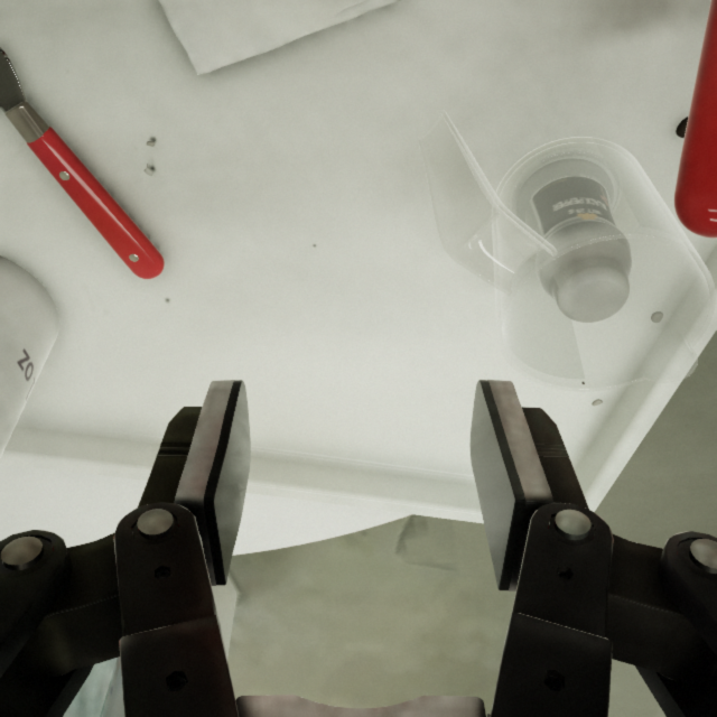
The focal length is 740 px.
(1) Need the farther of the knife at pixel (77, 178) and the clear plastic cup at pixel (592, 184) from the camera.
Solution: The knife is farther.
(2) Checking: how far is the surface at (574, 436) from the knife at pixel (77, 178)?
Solution: Somewhere around 322 mm.
(3) From the camera, how far is the surface at (574, 436)?
Solution: The camera is 466 mm from the surface at (574, 436).
(4) Roughly how much farther back than the surface at (383, 713) is the surface at (610, 46)?
Solution: The surface at (610, 46) sits 209 mm further back.
(5) I'd like to know the distance between the surface at (574, 643) and the clear plastic cup at pixel (592, 184).
Solution: I get 229 mm.
(6) Let me know the depth of the surface at (429, 374).
Solution: Looks like 431 mm.
